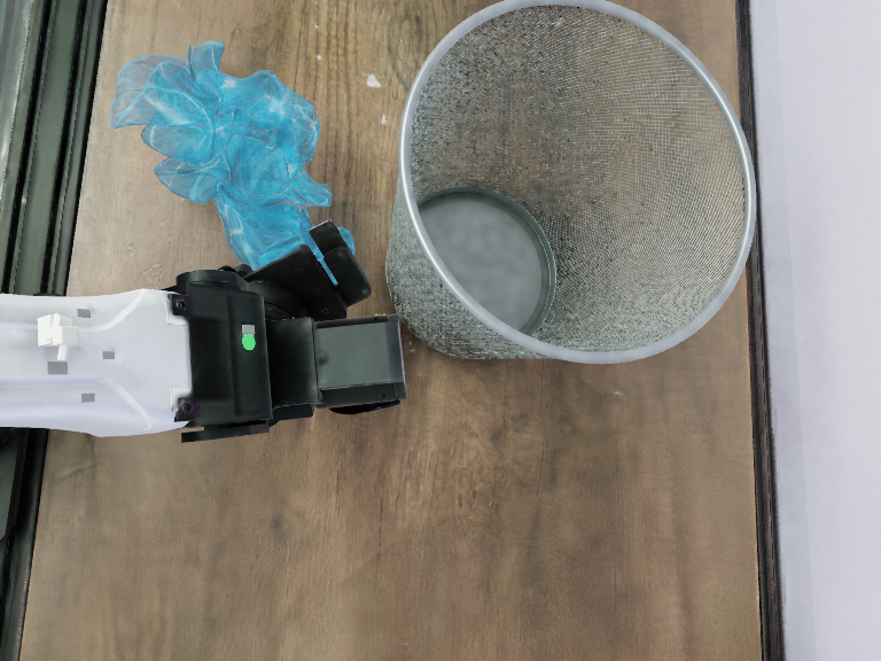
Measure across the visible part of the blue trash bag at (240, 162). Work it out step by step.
Actual size ~ 12.9 cm
Endpoints: (200, 204), (304, 98)
Apparent size = sqrt((304 - 200)**2 + (204 - 98)**2) = 148 px
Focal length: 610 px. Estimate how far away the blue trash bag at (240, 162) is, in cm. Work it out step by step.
Depth = focal length * actual size / apparent size = 610 * 12.9 / 148 = 53.2 cm
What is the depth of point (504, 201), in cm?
64.7
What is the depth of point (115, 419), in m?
0.25
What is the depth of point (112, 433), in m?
0.27
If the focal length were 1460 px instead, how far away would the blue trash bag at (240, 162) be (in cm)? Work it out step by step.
Depth = focal length * actual size / apparent size = 1460 * 12.9 / 148 = 127.3 cm
